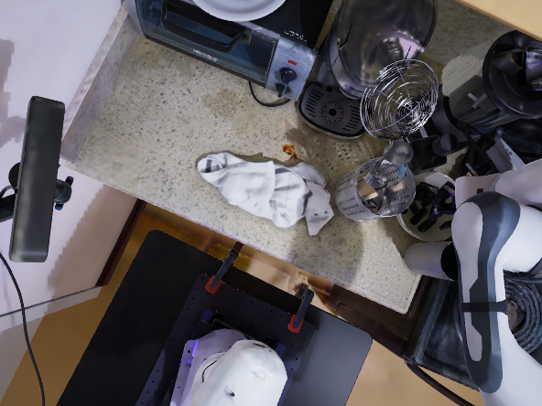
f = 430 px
Quick one: depth of the coffee maker drip plate at x=343, y=102? Give it in centimeters. -> 101
Quick one: depth of the white cloth at x=246, y=181? Give it in centimeters. -> 94
Quick one: depth of the point at x=231, y=174? Give it in centimeters. -> 95
Quick one: depth of the silver round strainer at x=434, y=81? Give it in centimeters. -> 73
Quick one: depth of the point at x=157, y=272? Give it in centimeters. -> 102
Quick one: depth of the point at x=281, y=400? Give it in centimeters. -> 101
Who's farther from the camera here, the point at x=369, y=46 or the point at x=211, y=261? -> point at x=211, y=261
I'd like the distance from the camera to the point at x=430, y=383. Give it in centimeters. -> 99
